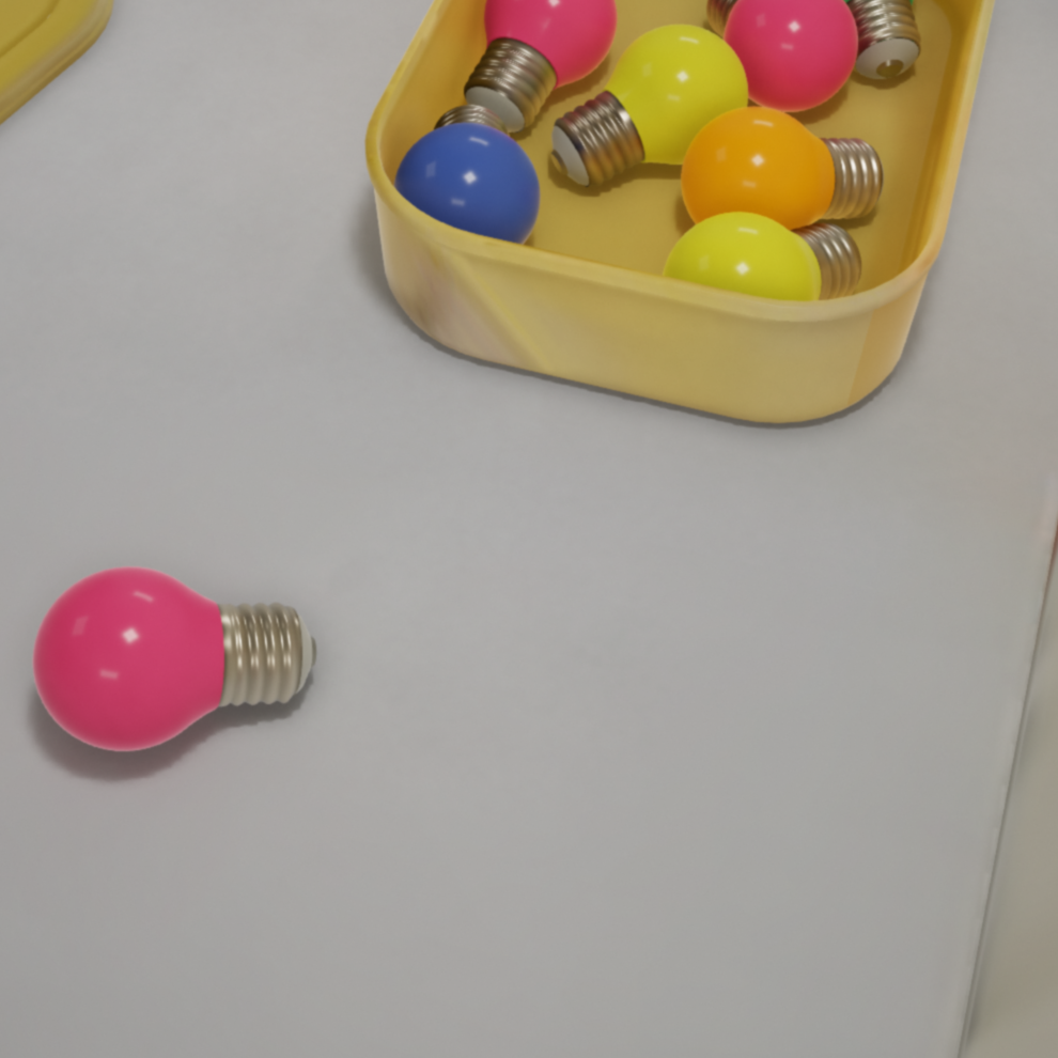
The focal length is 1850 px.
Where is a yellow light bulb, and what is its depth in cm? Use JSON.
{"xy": [646, 100], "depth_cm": 56.3}
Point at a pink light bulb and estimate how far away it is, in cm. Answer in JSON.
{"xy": [154, 664], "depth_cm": 42.1}
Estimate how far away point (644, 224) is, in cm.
57.2
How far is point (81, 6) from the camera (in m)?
0.626
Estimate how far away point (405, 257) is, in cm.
51.7
